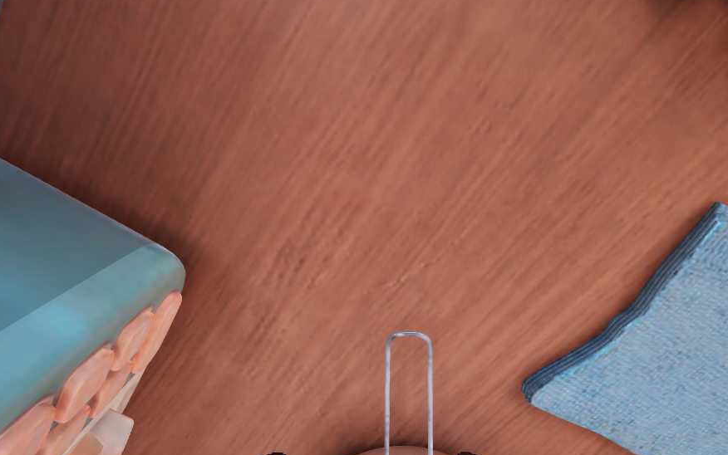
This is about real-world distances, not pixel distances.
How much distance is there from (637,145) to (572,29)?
4.8 centimetres

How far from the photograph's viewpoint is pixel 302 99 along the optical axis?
0.152 meters

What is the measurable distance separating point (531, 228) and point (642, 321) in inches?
2.35

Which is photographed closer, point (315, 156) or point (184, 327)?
point (315, 156)

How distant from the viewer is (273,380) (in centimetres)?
18.6

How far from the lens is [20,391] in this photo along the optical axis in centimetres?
7.9

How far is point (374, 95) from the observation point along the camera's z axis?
15.1cm

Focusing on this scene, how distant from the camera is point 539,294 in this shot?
17.1 cm

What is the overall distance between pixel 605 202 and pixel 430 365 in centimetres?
9.2

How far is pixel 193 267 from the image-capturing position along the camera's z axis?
0.562 feet

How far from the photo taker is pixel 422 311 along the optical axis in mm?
174

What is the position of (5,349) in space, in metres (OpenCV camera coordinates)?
(-0.070, 0.024, 0.080)

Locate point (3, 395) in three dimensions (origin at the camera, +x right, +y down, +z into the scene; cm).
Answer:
(-6.6, 3.1, 7.5)

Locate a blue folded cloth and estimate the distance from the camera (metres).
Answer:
(701,379), 0.170 metres

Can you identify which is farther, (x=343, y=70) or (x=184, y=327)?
(x=184, y=327)

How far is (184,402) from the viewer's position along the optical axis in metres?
0.191

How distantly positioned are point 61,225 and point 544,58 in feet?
0.527
